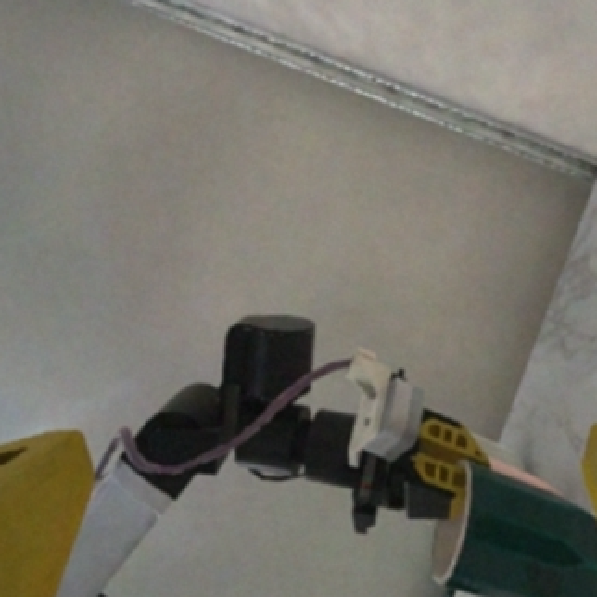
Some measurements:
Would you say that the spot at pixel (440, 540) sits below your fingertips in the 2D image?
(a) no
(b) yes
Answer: (b)
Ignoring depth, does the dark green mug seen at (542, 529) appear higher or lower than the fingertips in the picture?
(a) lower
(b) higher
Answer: (a)
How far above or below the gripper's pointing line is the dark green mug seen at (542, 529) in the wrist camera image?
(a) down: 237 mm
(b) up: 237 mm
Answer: (a)
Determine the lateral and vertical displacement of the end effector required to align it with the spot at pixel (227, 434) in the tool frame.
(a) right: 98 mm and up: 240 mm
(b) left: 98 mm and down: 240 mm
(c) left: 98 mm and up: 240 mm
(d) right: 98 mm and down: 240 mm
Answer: (b)
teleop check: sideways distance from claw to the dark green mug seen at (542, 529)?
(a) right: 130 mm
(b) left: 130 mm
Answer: (a)
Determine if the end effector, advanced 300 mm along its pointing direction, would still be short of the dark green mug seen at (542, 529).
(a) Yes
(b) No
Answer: (b)
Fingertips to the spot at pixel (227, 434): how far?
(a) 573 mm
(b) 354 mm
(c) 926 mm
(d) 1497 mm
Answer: (b)
